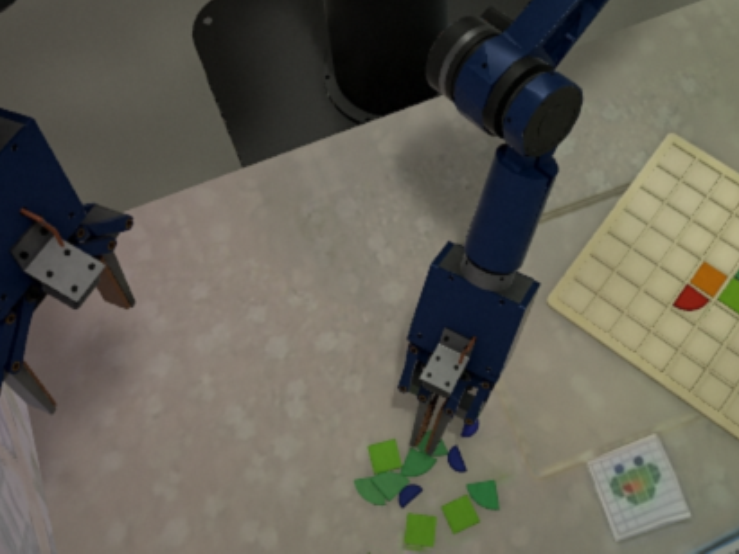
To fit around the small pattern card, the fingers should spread 70 mm.
